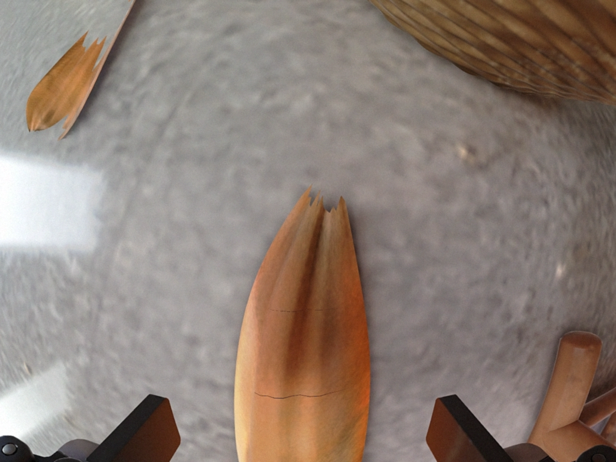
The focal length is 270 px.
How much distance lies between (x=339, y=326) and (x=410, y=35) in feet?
0.584

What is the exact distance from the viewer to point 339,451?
0.389ft

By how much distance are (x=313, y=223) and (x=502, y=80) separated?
149mm

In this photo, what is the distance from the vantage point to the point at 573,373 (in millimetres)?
107

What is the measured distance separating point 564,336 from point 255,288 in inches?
9.13

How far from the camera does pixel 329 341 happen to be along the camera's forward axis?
120mm

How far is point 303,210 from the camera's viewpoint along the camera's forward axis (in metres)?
0.126

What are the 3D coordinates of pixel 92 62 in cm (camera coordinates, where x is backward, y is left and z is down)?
(-13.2, 16.8, -13.2)

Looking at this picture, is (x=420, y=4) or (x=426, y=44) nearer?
(x=420, y=4)

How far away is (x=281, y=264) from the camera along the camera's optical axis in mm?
127

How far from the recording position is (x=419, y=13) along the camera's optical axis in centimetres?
9.7

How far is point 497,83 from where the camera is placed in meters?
0.129

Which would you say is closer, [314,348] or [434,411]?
[434,411]

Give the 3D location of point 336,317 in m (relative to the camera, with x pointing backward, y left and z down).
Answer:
(-0.121, -0.013, 0.041)

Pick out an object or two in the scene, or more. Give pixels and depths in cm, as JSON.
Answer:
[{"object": "golden-orange husk", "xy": [319, 340], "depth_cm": 11.8}]

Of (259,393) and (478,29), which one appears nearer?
(478,29)

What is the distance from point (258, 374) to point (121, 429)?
0.260ft

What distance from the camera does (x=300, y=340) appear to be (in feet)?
0.391
